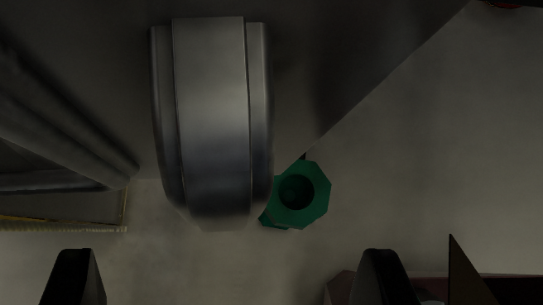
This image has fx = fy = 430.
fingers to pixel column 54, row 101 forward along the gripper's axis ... 6 millimeters.
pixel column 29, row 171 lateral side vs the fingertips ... Left.
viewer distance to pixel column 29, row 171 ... 192 millimeters.
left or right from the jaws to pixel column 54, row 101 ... Left.
